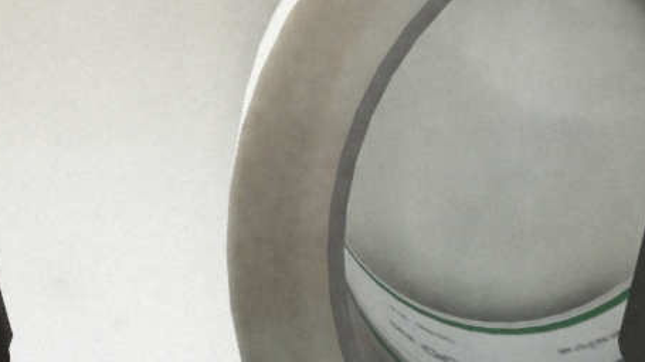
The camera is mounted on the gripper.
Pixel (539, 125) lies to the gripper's right.
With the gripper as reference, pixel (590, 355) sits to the right.
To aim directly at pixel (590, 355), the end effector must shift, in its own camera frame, down.
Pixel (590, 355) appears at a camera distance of 19.2 cm.
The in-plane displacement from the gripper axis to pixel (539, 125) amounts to 5.3 cm right and 6.1 cm down.
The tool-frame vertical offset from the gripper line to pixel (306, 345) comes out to 3.1 cm down.
